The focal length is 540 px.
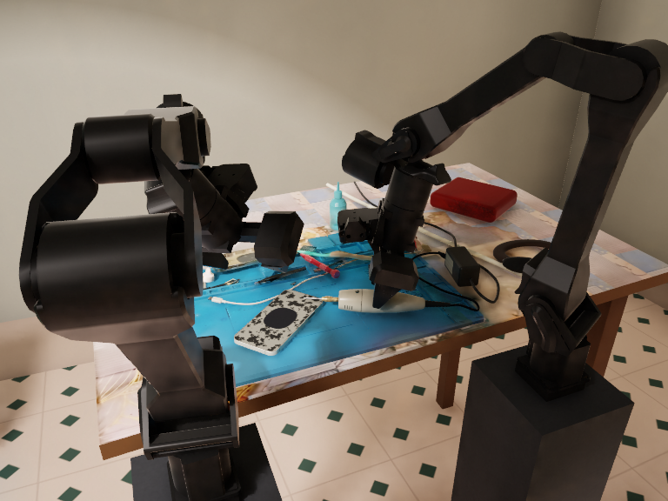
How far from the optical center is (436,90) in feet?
7.75

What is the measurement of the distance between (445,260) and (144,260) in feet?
2.42

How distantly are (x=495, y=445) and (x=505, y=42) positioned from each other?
2115 mm

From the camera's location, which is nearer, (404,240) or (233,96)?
(404,240)

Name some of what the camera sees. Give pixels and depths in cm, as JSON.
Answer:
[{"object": "dark red case", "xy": [478, 196], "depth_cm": 113.6}, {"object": "black power adapter", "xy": [461, 267], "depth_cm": 87.4}]

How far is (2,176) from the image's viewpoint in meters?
1.89

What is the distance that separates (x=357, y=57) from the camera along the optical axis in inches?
85.37

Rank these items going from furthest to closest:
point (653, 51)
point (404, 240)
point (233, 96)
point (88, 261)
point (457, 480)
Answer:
point (233, 96) → point (457, 480) → point (404, 240) → point (653, 51) → point (88, 261)

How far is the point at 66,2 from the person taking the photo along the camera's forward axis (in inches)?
68.20

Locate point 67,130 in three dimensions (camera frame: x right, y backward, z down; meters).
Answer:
(-0.938, -1.899, -0.424)

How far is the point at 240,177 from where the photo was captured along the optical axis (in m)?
0.62

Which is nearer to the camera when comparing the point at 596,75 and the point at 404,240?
the point at 596,75

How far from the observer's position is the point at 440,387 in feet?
5.46

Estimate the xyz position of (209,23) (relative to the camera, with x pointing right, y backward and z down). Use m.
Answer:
(-0.442, -1.913, -0.803)

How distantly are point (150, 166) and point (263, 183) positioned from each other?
1972 millimetres

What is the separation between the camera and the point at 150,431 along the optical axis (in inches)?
19.27

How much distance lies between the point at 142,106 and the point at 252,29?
49.1 cm

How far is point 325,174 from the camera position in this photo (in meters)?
2.35
